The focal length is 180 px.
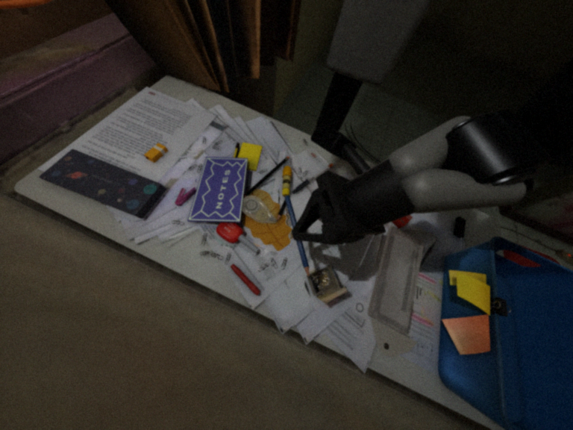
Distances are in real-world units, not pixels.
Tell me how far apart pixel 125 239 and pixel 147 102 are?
1.150 feet

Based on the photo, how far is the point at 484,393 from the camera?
231 mm

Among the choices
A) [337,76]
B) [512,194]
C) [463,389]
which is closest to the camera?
[512,194]

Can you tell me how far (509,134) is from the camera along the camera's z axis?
0.125m

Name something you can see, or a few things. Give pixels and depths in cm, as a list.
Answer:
- purple notebook (215, 184): 36.5 cm
- orange-yellow paper cutout (271, 235): 34.9 cm
- translucent pencil case (403, 278): 33.6 cm
- dark patterned pencil case (116, 187): 32.2 cm

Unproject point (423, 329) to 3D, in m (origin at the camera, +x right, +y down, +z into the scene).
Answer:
(0.251, 0.210, 0.323)

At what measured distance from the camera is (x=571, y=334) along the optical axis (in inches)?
11.17

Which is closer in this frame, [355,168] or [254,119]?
[355,168]

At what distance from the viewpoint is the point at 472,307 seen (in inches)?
11.40

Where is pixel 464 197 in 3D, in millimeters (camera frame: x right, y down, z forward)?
(137, -14, 136)

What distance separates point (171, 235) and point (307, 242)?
0.255 metres

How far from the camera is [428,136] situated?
153 mm

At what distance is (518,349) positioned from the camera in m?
0.323

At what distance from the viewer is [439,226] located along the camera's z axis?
41.9 cm

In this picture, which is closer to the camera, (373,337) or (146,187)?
(373,337)

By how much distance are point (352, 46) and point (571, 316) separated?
2.197 ft

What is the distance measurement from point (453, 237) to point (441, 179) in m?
0.395

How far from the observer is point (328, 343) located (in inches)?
11.57
